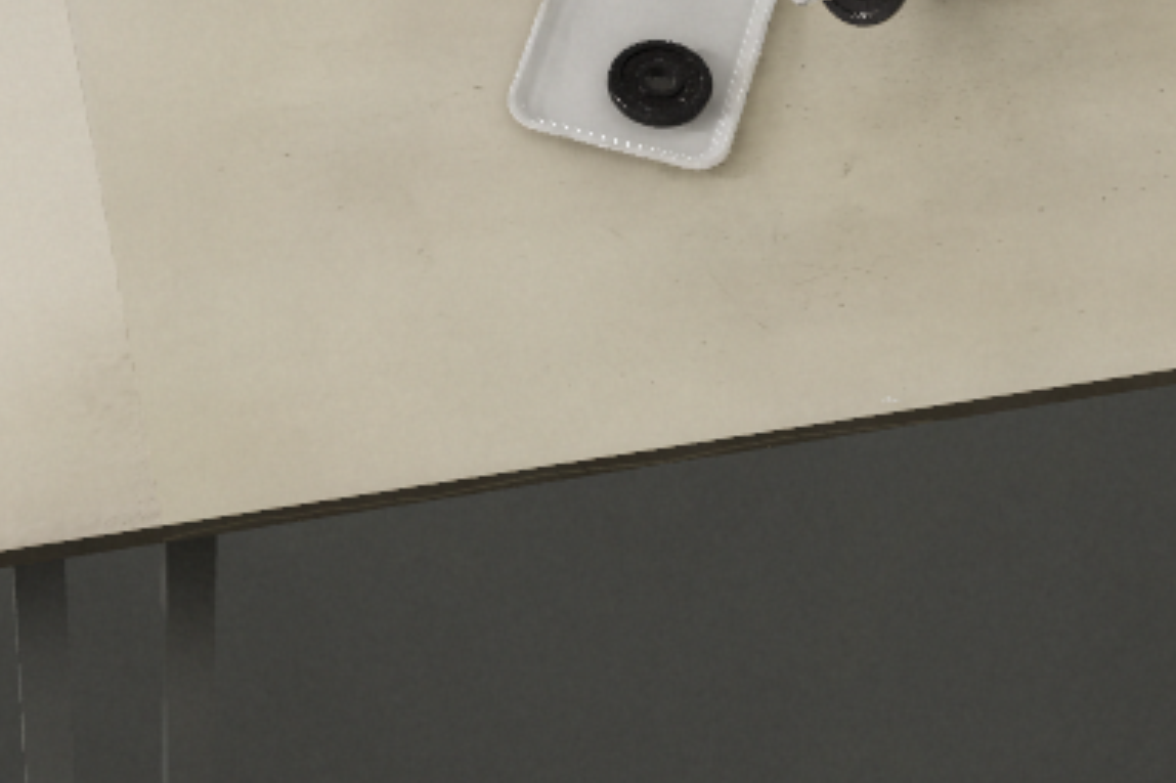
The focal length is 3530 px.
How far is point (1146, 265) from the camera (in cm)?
305.8
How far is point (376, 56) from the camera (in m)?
3.09
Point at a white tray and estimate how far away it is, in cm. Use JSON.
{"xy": [591, 7], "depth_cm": 315.6}
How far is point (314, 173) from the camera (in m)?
2.99
